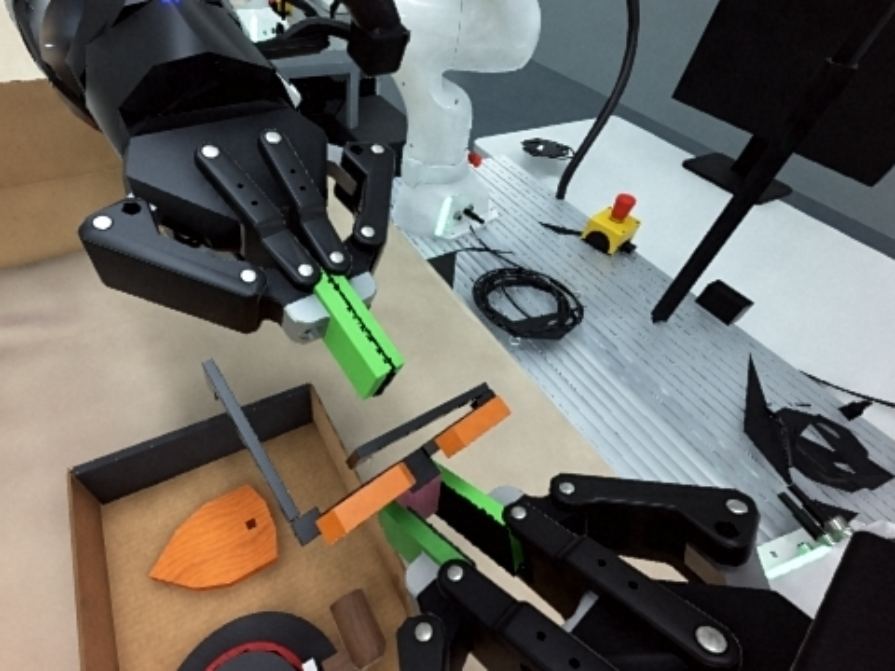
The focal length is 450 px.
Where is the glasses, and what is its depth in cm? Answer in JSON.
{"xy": [379, 491], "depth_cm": 13.8}
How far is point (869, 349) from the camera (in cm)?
81.2
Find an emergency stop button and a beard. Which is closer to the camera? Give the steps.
Emergency stop button: at (612, 233), depth ≈ 85.5 cm
Beard: at (222, 541), depth ≈ 34.4 cm
Depths: 34.4 < 85.5
Answer: beard
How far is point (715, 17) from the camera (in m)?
1.15
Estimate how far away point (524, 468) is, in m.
0.42
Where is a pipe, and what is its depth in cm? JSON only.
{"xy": [347, 608], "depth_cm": 28.7}
